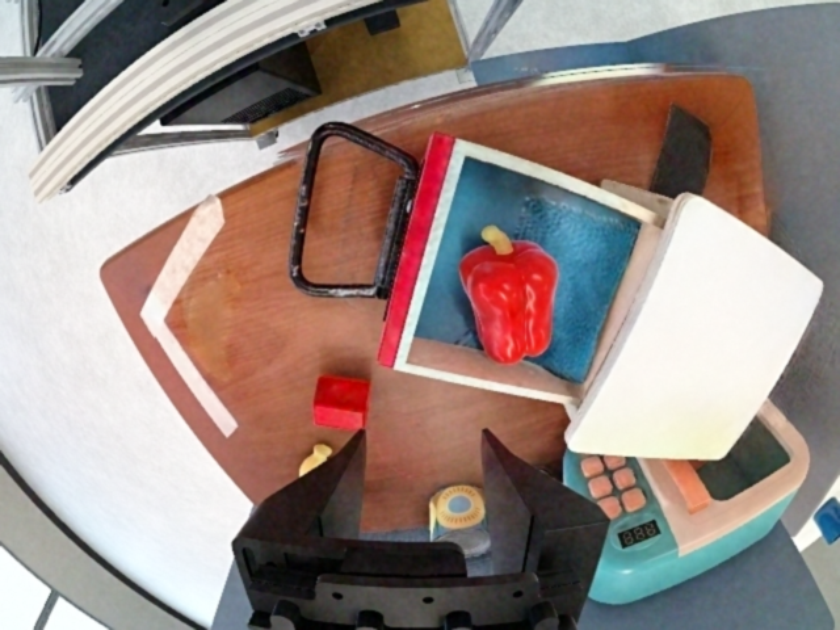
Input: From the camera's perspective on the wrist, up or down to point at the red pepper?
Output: Up.
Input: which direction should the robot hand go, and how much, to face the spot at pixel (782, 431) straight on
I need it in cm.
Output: Right: 31.1 cm / down: 4.6 cm.
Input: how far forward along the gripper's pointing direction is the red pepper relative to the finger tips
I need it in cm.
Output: Roughly 0.7 cm.
